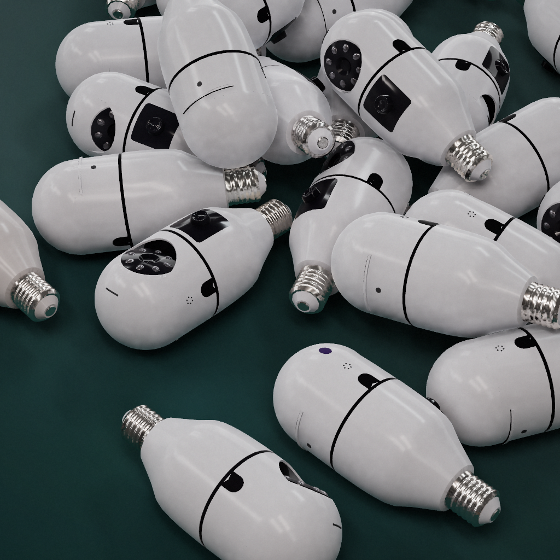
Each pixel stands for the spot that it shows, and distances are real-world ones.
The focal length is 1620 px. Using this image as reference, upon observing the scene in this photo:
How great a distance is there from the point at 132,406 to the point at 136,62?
300mm

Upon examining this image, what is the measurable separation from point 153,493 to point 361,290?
0.584ft

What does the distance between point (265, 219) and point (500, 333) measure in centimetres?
18.8

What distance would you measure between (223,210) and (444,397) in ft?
0.667

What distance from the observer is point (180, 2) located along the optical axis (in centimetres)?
110.5

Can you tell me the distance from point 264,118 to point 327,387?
0.695ft

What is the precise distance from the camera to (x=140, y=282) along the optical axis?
100.8 centimetres

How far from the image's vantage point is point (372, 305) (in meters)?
1.007

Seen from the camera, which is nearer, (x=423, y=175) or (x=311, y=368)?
(x=311, y=368)

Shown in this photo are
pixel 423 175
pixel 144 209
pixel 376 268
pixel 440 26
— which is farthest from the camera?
pixel 440 26

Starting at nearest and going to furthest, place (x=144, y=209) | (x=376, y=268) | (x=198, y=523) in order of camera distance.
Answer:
1. (x=198, y=523)
2. (x=376, y=268)
3. (x=144, y=209)

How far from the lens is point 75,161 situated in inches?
43.02

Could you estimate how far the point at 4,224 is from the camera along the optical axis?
3.438 ft

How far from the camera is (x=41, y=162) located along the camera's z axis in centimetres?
119.3

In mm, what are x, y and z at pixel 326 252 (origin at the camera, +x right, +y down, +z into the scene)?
(30, -17, 1047)

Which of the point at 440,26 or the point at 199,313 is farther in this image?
the point at 440,26

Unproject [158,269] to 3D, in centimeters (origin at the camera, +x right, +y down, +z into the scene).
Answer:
(-7.6, -0.7, 101.5)

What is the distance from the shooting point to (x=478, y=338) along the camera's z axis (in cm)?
97.9

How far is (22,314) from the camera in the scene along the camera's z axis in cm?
107.6

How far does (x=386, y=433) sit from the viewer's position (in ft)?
3.021

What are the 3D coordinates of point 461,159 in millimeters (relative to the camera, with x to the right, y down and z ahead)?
(121, -80, 1080)

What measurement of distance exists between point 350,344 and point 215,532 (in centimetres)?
20.9
